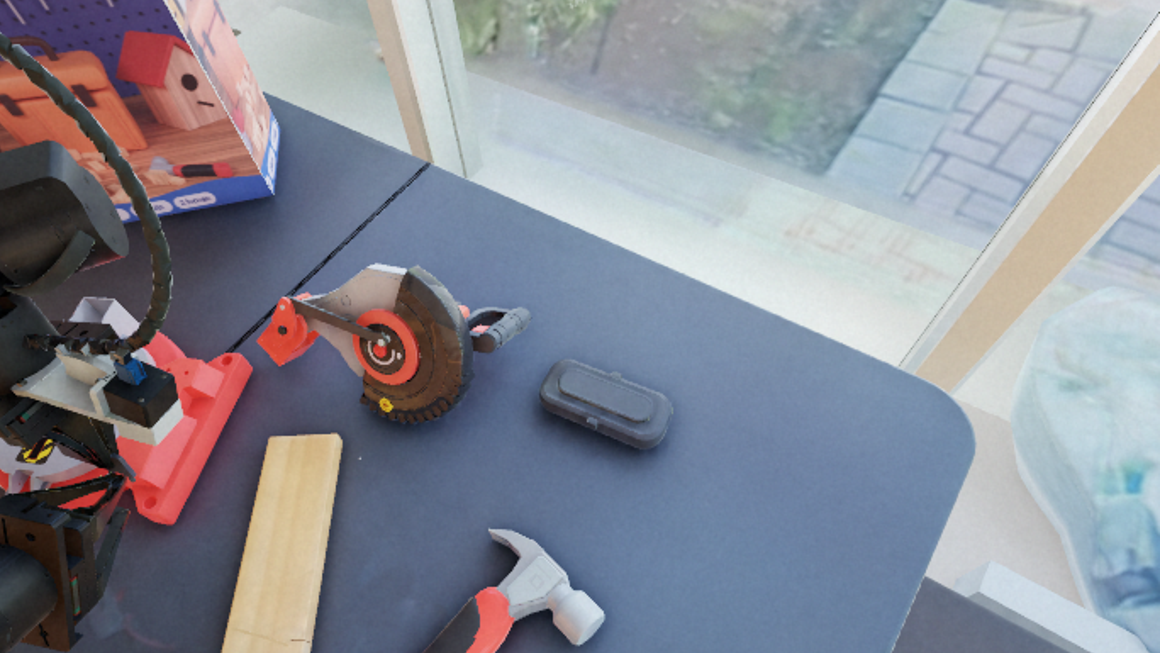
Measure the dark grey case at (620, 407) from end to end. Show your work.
Actual size ~ 11.1 cm
Opposite edges: (546, 376), (667, 427)
Size in the image = sqrt((667 - 546)**2 + (427 - 376)**2) = 131 px
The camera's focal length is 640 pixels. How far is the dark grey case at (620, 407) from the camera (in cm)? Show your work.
Depth = focal length * actual size / size in the image = 640 * 11.1 / 131 = 54.2 cm
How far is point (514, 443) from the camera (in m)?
0.552
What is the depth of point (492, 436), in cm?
55.7
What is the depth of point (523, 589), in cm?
46.1
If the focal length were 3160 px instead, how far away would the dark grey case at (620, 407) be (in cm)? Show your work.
Depth = focal length * actual size / size in the image = 3160 * 11.1 / 131 = 267.8 cm
